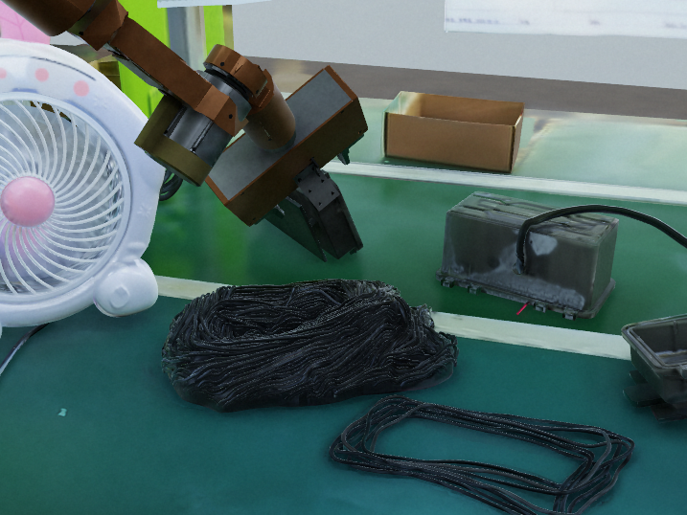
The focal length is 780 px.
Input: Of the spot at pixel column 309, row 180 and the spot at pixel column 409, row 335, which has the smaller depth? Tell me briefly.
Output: The spot at pixel column 409, row 335 is nearer the lens.
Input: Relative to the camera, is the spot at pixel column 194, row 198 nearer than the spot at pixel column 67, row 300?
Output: Nope.
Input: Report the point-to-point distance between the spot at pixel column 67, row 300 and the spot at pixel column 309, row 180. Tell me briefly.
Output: approx 255 mm
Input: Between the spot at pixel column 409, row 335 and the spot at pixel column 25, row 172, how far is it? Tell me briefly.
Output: Close to 362 mm.
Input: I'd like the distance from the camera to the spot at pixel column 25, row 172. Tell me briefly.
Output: Roughly 678 mm.
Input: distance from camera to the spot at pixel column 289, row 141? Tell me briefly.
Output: About 695 mm.
